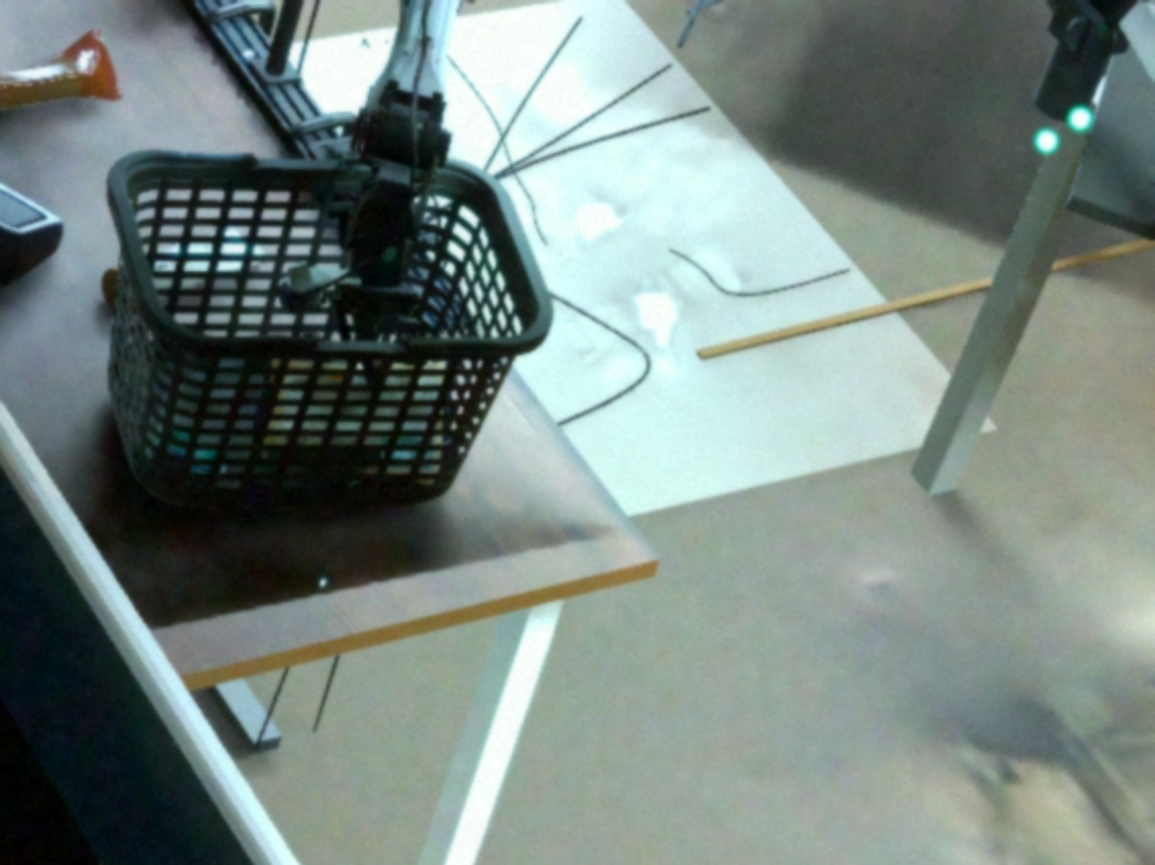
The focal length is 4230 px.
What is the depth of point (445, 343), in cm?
423.6
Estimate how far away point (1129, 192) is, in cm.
524.0
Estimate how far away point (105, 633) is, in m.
3.696
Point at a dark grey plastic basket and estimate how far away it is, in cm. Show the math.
Location: (223, 402)
Opposite edges: (112, 329), (548, 329)
Apparent size = 548 − 112 = 436 px
Actual size ≈ 45.2 cm
Depth = focal length × actual size / apparent size = 4230 × 45.2 / 436 = 438.5 cm
